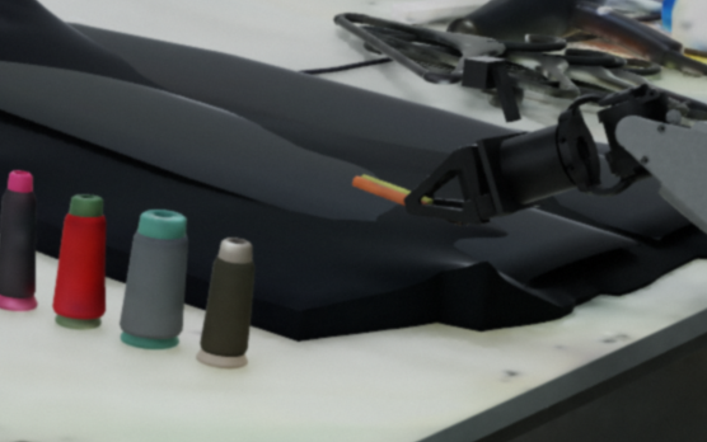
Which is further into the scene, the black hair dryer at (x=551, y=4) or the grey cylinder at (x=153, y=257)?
the black hair dryer

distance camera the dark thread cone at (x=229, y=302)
around 408 cm

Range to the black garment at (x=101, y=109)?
around 463 cm

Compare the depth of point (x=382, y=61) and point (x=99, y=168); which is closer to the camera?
point (x=99, y=168)

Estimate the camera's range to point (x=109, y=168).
around 450 cm

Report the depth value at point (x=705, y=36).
around 545 cm

